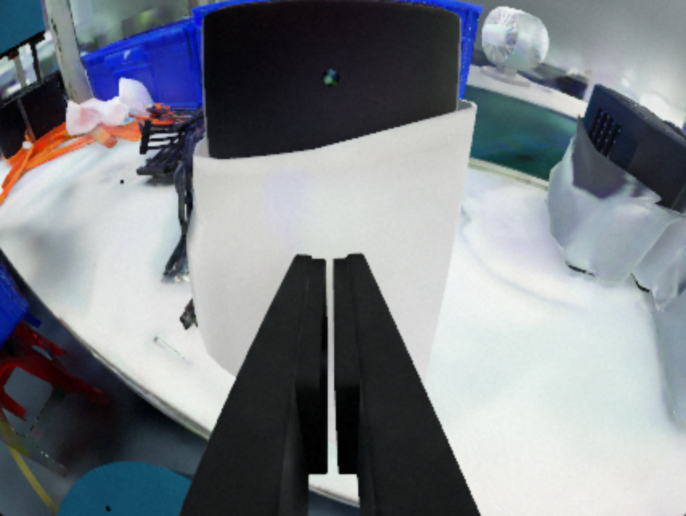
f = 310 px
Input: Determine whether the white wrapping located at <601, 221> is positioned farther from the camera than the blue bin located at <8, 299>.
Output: no
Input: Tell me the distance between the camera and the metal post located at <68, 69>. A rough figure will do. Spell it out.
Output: forty-one centimetres
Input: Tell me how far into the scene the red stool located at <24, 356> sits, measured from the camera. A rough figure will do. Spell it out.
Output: forty-nine centimetres
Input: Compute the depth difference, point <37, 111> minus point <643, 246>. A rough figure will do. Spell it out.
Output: twenty-four centimetres
